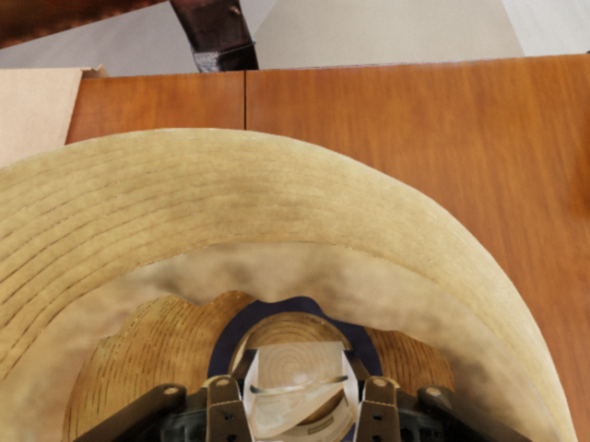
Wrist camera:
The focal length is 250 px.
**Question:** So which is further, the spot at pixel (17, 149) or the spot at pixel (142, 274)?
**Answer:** the spot at pixel (17, 149)

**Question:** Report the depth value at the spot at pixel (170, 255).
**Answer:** about 98 millimeters

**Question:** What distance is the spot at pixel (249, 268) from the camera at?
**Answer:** about 99 millimeters

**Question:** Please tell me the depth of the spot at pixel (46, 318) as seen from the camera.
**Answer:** about 95 millimeters

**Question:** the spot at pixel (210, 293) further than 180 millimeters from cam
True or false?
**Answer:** false

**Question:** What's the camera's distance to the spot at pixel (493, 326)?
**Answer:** about 97 millimeters

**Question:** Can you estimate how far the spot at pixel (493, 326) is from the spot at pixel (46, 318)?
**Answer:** about 173 millimeters

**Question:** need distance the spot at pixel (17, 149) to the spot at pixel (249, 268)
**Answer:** about 258 millimeters

